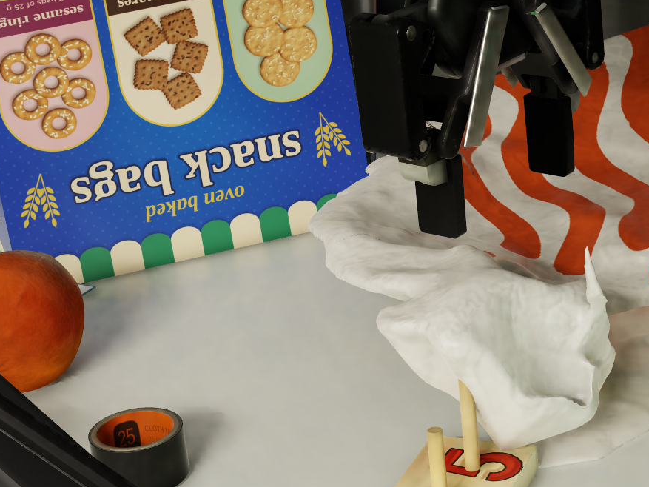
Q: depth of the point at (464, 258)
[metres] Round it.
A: 0.85 m
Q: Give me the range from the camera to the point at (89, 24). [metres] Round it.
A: 1.06 m
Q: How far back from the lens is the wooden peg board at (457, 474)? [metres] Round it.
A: 0.80 m
